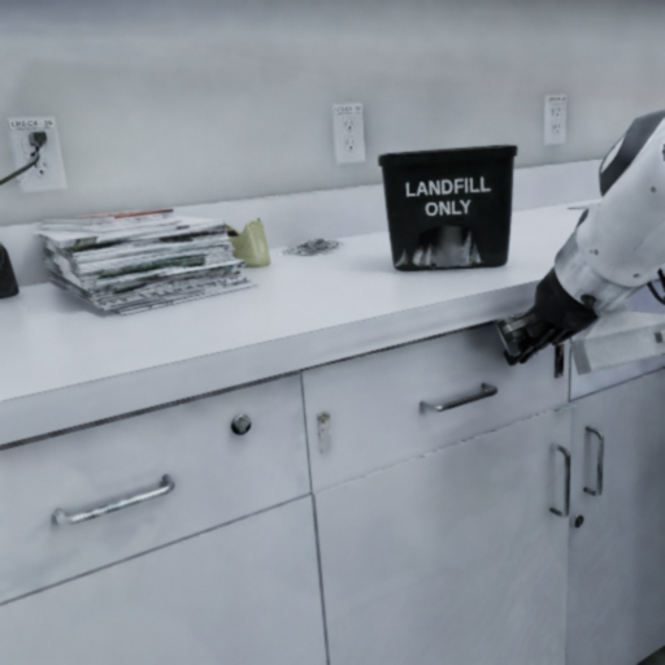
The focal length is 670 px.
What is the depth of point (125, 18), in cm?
111.9
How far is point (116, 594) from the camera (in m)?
0.67
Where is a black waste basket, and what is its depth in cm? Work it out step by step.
Position in the image: (414, 208)
Endpoints: (387, 214), (511, 205)
Span in the image = √((511 - 387)² + (214 - 205)²) = 124 px
Physical span ≈ 17.0 cm
Depth = focal length × physical span / span in the image = 670 × 17.0 / 124 = 91.9 cm
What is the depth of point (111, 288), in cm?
87.9
